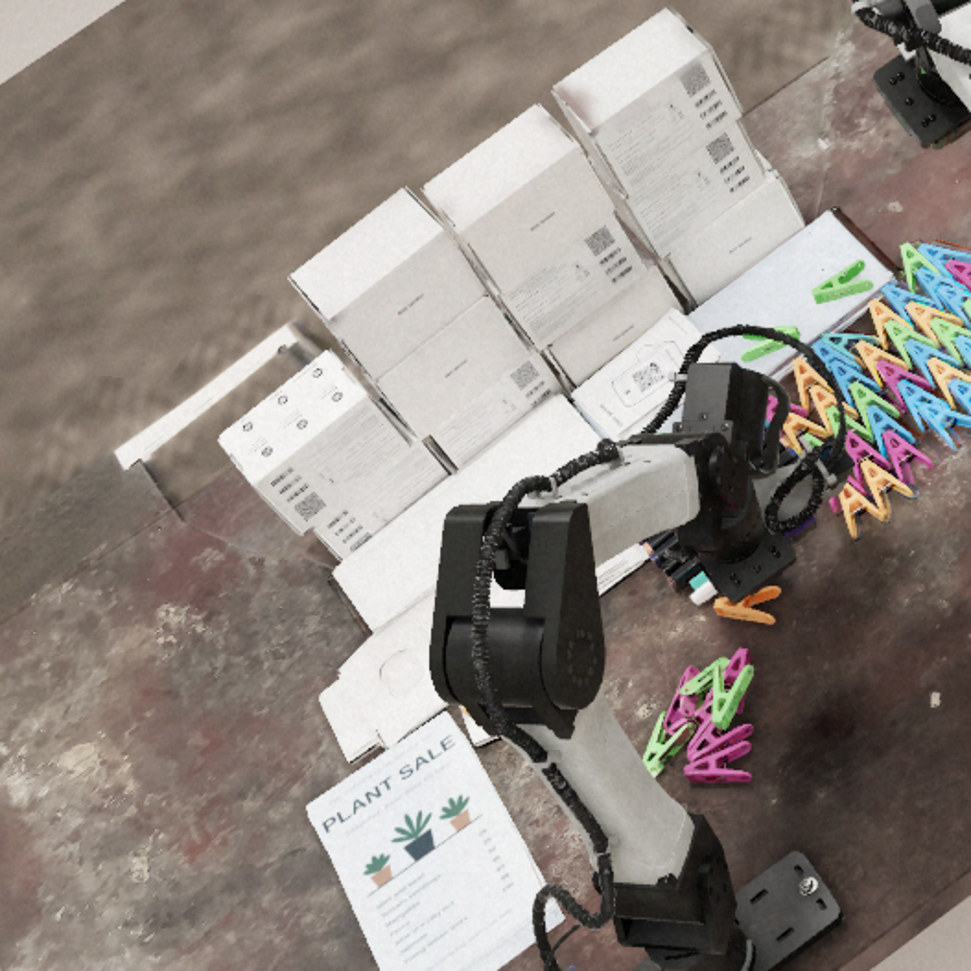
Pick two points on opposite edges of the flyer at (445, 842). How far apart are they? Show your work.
Physical size ≈ 14.4 cm
Edges: (348, 892), (504, 813)
Size in pixels = √((504 − 348)² + (892 − 813)²) = 175 px
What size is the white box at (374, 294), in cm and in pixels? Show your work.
Physical size ≈ 13.0 cm
Edges: (329, 330), (451, 234)
Size in pixels = √((451 − 329)² + (330 − 234)²) = 155 px
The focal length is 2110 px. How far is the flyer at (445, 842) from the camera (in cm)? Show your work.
Depth = focal length × physical size ÷ size in pixels = 2110 × 14.4 ÷ 175 = 173.6 cm
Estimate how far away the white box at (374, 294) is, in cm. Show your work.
Depth = focal length × physical size ÷ size in pixels = 2110 × 13.0 ÷ 155 = 177.0 cm
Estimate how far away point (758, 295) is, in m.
1.949
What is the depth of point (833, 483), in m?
1.659
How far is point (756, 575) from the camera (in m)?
1.650
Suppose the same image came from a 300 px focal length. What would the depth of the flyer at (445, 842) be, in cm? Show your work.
Depth = focal length × physical size ÷ size in pixels = 300 × 14.4 ÷ 175 = 24.7 cm
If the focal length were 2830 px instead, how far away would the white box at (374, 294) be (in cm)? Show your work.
Depth = focal length × physical size ÷ size in pixels = 2830 × 13.0 ÷ 155 = 237.4 cm
